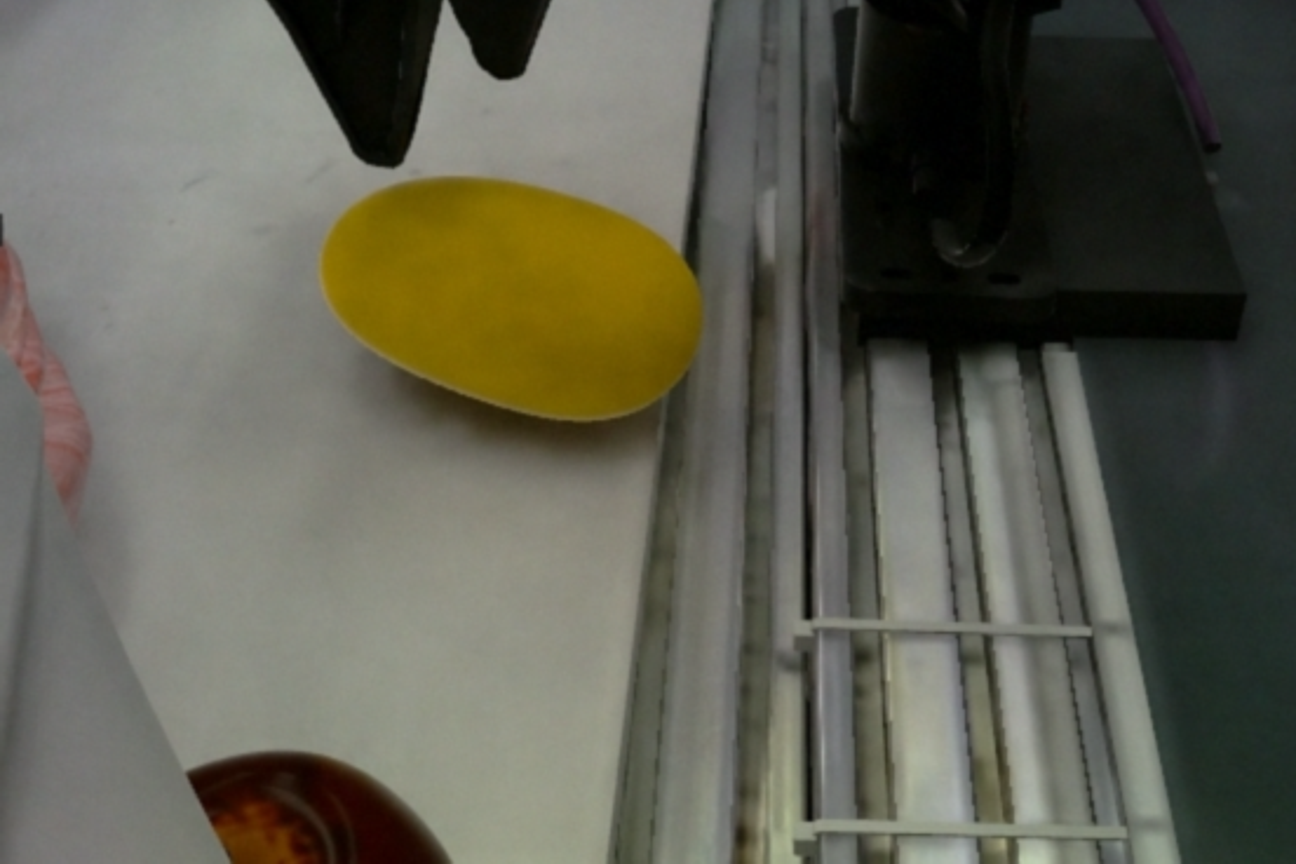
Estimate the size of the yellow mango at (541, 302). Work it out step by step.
Actual span ~ 11.9 cm
Edge pixels: (328, 231), (694, 353)
Span in pixels = sqrt((694 - 328)**2 + (353 - 231)**2) = 386 px
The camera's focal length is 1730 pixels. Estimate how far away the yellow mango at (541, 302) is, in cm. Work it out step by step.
Depth = focal length * actual span / span in pixels = 1730 * 11.9 / 386 = 53.3 cm
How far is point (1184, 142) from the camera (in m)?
0.655
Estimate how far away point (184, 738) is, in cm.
45.1
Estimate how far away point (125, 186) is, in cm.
65.5
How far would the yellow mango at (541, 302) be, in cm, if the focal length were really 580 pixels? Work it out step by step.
Depth = focal length * actual span / span in pixels = 580 * 11.9 / 386 = 17.9 cm
